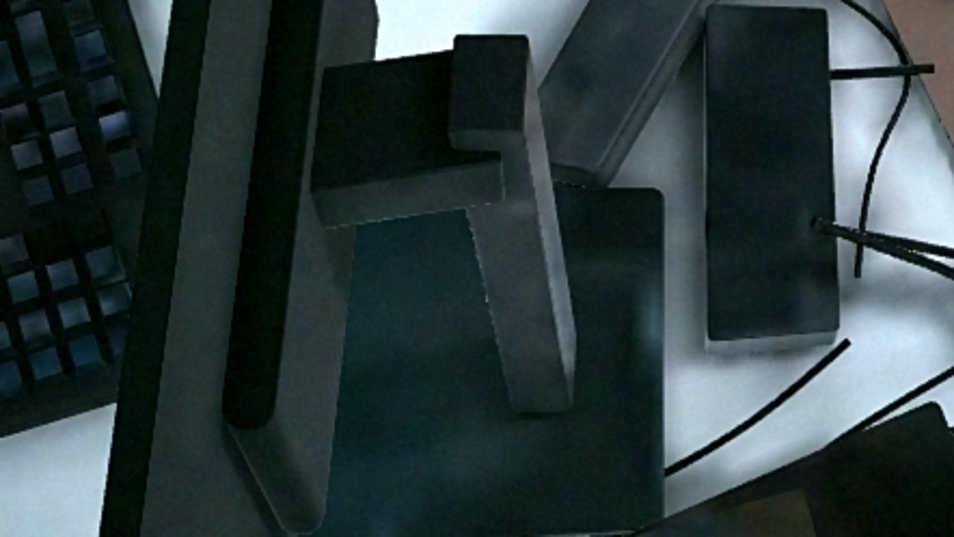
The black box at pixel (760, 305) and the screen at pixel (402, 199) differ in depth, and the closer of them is the screen.
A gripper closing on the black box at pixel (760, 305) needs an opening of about 6 cm.
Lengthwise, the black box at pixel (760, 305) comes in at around 16 cm.
